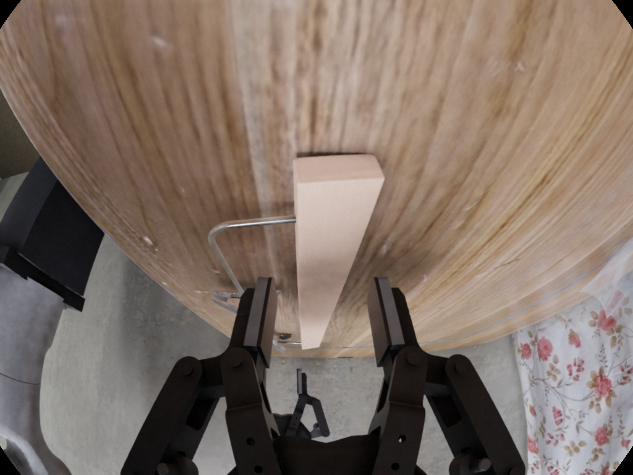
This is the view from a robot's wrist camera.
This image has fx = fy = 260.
[request] The spot at (352, 107): less than 28 mm from camera?
[reply] No.
[request] The wooden trouser hanger near (354, 186): less than 40 mm from camera?
[reply] No.
[request] The spot at (219, 136): less than 200 mm from camera?
[reply] Yes.
